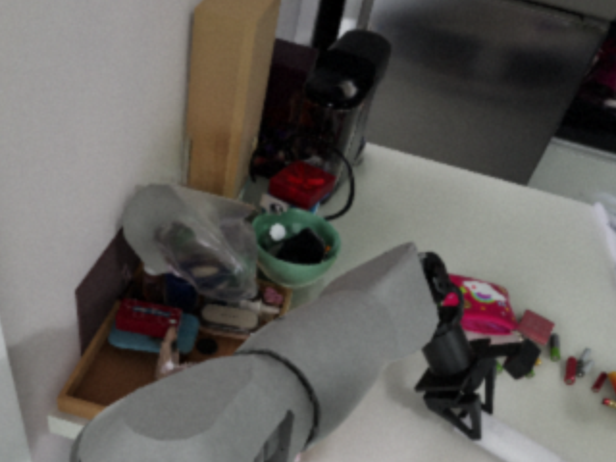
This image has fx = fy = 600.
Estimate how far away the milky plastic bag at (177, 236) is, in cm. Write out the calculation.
Physical span: about 17.9 cm
Edges: (123, 223), (257, 257)
Apparent span = sqrt((257 - 123)^2 + (257 - 223)^2) = 138 px
Depth = focal length * physical span / apparent span = 600 * 17.9 / 138 = 77.8 cm
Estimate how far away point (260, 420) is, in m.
0.388
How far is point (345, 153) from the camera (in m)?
1.038
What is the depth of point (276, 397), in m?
0.412
